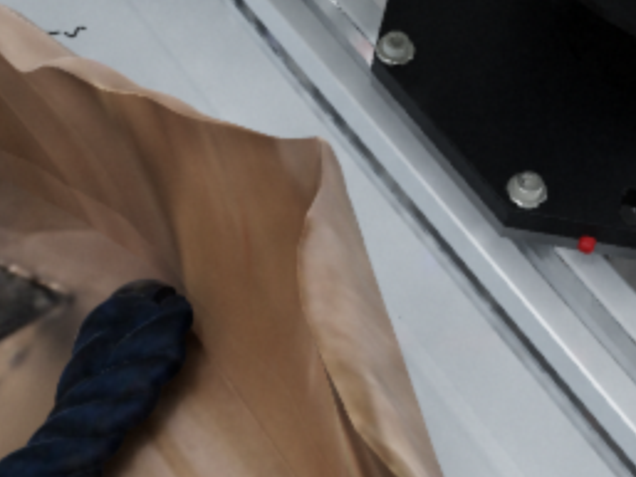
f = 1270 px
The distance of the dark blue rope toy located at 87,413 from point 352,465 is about 72 millimeters.
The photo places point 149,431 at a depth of 339 millimeters.
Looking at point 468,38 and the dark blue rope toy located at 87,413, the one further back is point 468,38.
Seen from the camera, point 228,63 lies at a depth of 409 millimeters.
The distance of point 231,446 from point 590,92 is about 142 millimeters.
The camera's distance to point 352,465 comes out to 286 millimeters.
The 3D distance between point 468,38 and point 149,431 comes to 144 millimeters.
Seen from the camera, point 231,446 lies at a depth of 339 millimeters.
